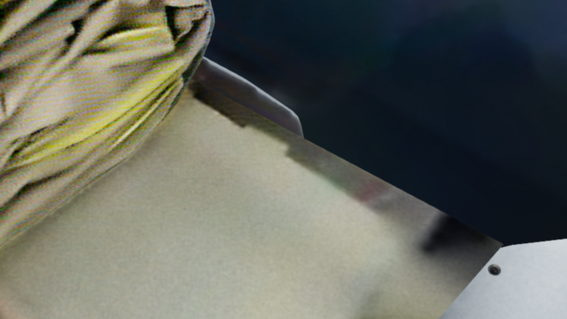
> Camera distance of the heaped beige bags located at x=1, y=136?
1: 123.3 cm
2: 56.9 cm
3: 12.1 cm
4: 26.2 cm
2
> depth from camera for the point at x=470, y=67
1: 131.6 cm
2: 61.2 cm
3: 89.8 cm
1
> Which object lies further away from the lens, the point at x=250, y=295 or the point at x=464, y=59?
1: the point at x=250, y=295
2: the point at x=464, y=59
2
